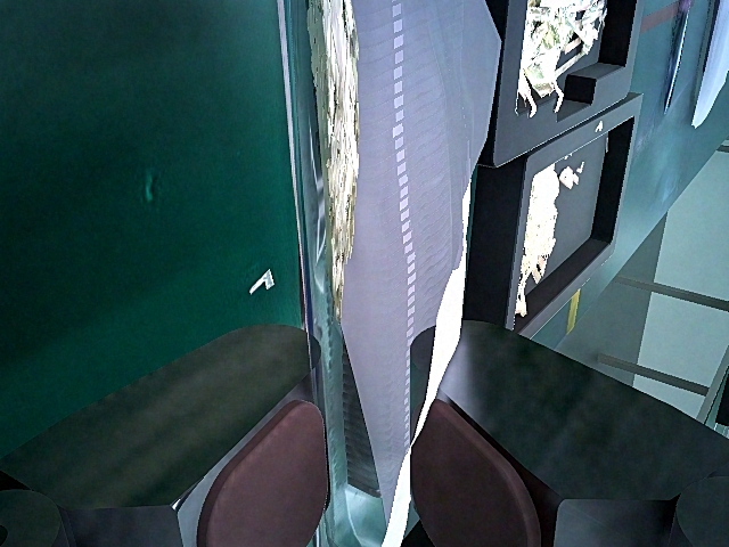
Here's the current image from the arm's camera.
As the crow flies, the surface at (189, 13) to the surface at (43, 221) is 6.9 centimeters.
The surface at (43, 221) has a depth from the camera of 18.0 centimeters.
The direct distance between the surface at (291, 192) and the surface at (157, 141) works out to 6.4 centimeters.
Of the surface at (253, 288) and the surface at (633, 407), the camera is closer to the surface at (633, 407).
